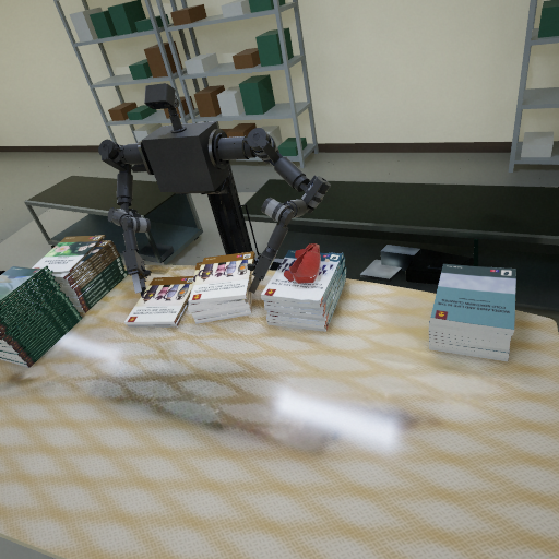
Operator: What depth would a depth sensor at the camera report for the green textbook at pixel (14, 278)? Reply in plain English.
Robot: The estimated depth of the green textbook at pixel (14, 278) from the camera is 1.66 m.
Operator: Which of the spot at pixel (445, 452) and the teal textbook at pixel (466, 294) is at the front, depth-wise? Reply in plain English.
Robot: Of the spot at pixel (445, 452) and the teal textbook at pixel (466, 294), the camera is closer to the spot at pixel (445, 452).
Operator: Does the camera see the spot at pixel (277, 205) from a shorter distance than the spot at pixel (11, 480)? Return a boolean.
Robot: False
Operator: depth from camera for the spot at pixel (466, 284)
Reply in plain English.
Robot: As far as I can tell, the spot at pixel (466, 284) is 1.33 m from the camera.
